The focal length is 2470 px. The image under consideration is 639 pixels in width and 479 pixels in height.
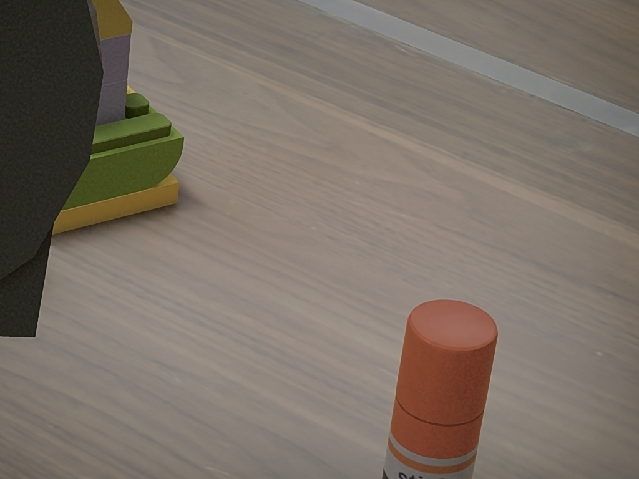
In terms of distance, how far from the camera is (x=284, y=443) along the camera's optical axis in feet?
2.67

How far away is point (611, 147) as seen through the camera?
100.4cm

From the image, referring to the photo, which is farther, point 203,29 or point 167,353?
point 203,29

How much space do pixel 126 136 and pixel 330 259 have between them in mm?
87

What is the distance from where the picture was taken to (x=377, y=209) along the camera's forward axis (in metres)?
0.94

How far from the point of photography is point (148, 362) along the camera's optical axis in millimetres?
844

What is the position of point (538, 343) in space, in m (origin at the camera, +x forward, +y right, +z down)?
(0.880, 0.078, 0.037)

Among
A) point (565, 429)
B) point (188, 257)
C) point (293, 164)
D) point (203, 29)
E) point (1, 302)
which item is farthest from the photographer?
point (203, 29)

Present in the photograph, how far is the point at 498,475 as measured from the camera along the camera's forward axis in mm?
813

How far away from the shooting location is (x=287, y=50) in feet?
3.42

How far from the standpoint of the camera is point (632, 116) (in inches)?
40.42

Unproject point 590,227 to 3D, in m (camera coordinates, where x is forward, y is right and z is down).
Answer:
(0.949, 0.104, -0.004)

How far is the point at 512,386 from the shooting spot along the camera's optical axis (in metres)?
0.86

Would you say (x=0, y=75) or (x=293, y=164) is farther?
(x=293, y=164)

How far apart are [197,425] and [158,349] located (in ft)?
0.14

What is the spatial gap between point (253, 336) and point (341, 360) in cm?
3.2

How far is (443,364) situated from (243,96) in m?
0.34

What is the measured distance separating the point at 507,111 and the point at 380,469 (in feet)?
0.83

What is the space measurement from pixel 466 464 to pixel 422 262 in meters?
0.21

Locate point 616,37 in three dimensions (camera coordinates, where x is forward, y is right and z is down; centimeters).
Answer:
(108.6, 13.0, -8.9)

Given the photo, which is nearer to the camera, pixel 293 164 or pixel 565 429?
pixel 565 429

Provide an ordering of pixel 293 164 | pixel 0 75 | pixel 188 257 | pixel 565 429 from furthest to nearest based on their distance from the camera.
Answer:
pixel 293 164, pixel 188 257, pixel 565 429, pixel 0 75

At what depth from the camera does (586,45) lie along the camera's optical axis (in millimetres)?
1076
